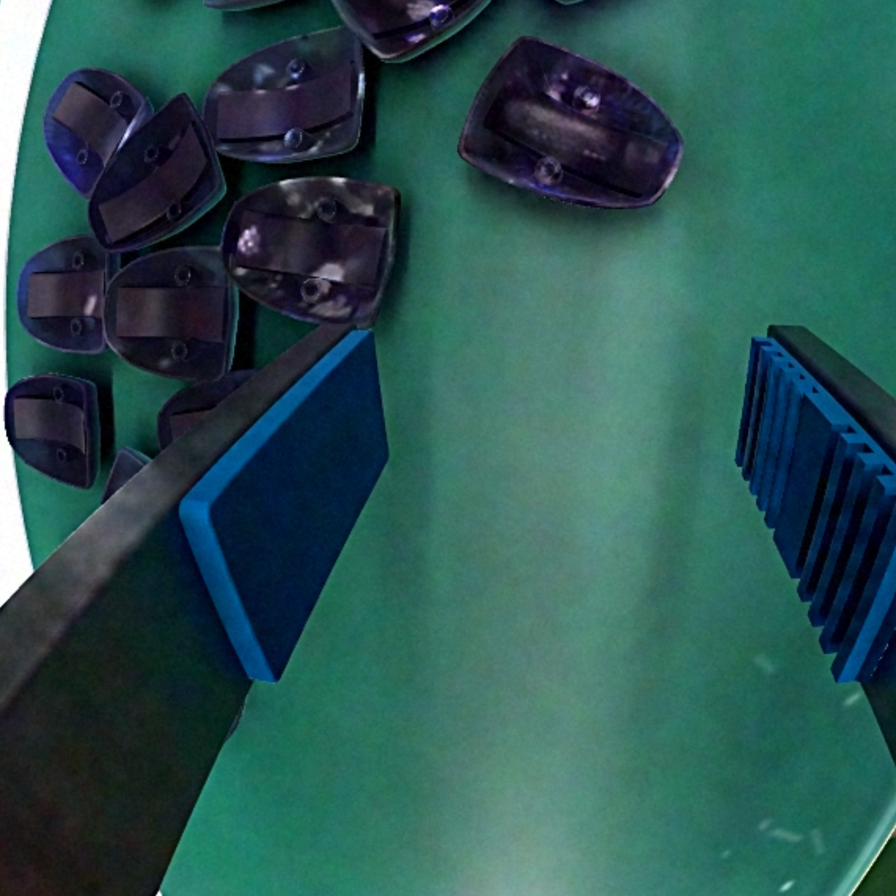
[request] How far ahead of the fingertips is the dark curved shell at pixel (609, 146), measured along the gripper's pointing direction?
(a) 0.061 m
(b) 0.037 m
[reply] a
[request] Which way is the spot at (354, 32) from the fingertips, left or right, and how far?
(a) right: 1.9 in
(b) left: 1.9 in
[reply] b
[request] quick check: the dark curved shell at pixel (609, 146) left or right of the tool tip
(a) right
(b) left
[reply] a
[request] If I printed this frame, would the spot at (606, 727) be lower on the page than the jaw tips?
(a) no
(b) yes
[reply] b
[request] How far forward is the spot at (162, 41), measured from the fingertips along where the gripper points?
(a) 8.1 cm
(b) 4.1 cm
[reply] a
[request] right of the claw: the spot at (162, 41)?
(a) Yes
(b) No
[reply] b
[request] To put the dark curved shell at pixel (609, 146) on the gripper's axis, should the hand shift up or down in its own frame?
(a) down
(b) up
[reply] b
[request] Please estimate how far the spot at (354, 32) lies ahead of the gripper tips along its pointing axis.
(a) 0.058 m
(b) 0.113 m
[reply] a
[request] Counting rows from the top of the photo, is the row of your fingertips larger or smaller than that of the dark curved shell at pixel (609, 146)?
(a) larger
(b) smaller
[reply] a
